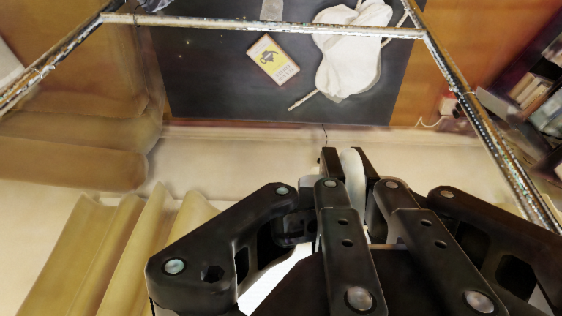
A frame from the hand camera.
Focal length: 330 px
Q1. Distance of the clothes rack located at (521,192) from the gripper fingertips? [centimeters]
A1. 32.3

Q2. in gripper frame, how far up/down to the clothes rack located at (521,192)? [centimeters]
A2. down: 12.1

